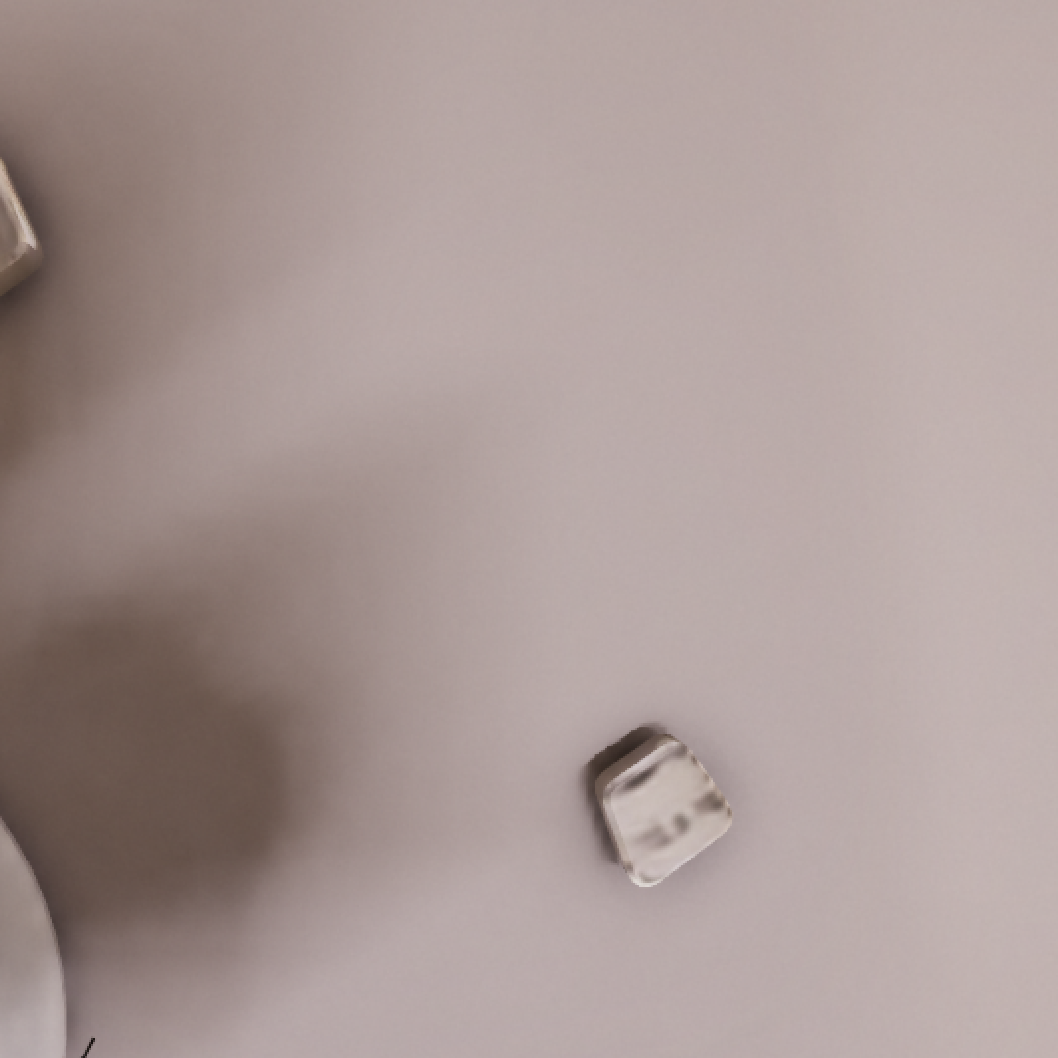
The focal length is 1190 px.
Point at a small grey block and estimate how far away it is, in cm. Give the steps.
Position in the image: (656, 789)
Opposite edges: (621, 759), (691, 857)
Size in the image = √((691 − 621)² + (857 − 759)²) = 120 px
Real size ≈ 1.9 cm
Distance from the camera = focal length × real size / size in the image = 1190 × 1.9 / 120 = 18.8 cm
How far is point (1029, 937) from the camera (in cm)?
19.8
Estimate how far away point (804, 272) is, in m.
0.189
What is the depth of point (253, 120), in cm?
18.7
